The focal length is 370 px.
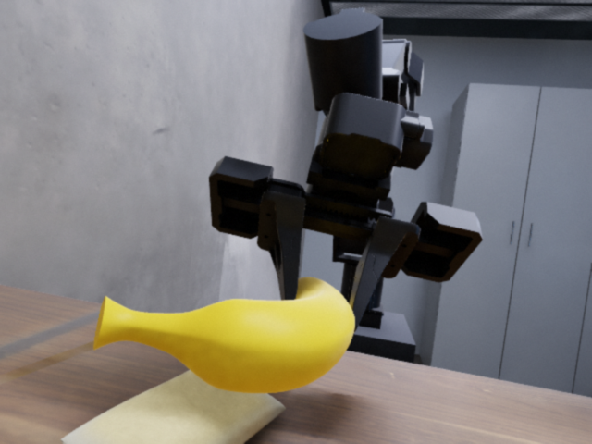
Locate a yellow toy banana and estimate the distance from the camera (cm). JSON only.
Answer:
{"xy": [272, 335], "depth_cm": 13.7}

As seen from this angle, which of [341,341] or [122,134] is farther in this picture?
[122,134]

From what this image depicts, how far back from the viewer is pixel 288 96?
6.448 ft

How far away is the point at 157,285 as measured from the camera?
3.020 feet

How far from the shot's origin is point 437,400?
0.308m

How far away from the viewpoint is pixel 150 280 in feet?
2.907

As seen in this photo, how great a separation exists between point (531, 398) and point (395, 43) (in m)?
0.436

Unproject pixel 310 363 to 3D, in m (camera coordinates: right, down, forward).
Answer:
(0.006, 0.056, 0.146)

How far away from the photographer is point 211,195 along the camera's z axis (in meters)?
0.261

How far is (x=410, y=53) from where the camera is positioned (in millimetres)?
515

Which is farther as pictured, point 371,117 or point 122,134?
point 122,134

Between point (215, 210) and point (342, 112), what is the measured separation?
116mm

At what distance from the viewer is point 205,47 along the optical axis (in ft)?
3.362

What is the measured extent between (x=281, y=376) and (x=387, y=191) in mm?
157

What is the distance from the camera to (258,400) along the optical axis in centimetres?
23.9

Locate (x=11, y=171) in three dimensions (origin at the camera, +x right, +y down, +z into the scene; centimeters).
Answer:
(-39.9, -7.1, 51.8)

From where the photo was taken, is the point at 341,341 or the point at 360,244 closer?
the point at 341,341

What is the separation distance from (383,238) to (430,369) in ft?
0.675
